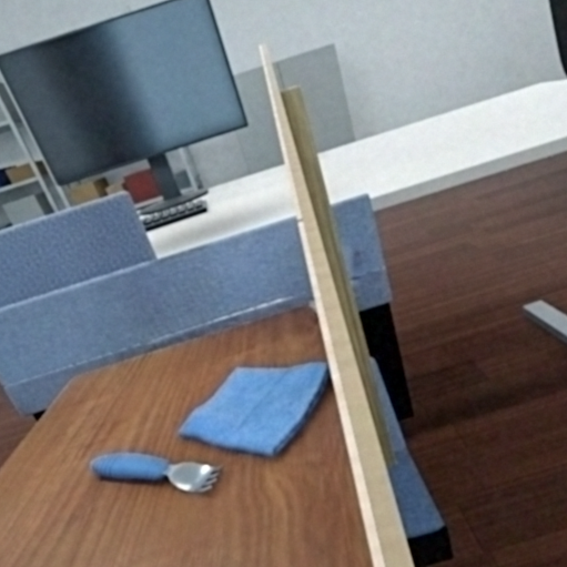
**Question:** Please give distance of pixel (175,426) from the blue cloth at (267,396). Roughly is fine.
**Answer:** about 10cm

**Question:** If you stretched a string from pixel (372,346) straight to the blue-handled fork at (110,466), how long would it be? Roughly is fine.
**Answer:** about 43cm

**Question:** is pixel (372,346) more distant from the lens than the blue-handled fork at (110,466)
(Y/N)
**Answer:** Y

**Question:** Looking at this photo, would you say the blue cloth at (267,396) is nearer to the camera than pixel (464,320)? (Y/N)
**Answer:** Y

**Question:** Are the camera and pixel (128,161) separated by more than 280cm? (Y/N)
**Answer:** N

